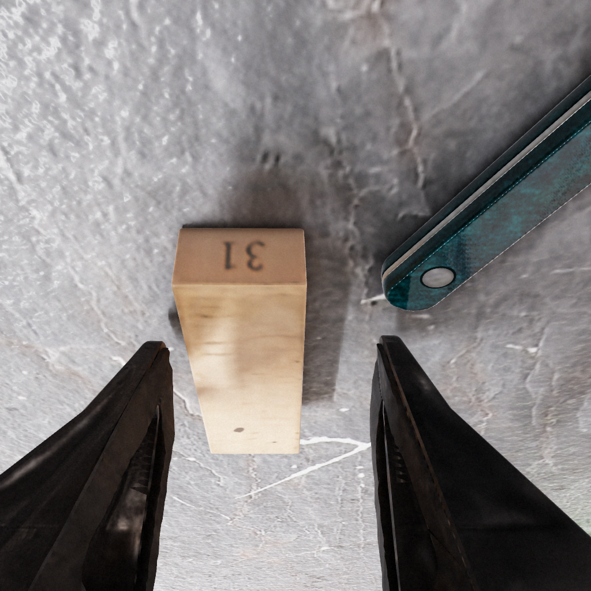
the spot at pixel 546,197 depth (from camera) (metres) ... 0.103
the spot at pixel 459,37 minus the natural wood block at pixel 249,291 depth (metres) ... -0.023
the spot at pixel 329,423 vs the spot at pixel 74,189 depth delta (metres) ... 0.076
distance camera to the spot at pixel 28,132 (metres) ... 0.104
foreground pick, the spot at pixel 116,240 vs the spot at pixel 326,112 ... spot at pixel 326,112
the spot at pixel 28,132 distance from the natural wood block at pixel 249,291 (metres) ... 0.046
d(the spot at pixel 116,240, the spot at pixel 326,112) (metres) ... 0.051
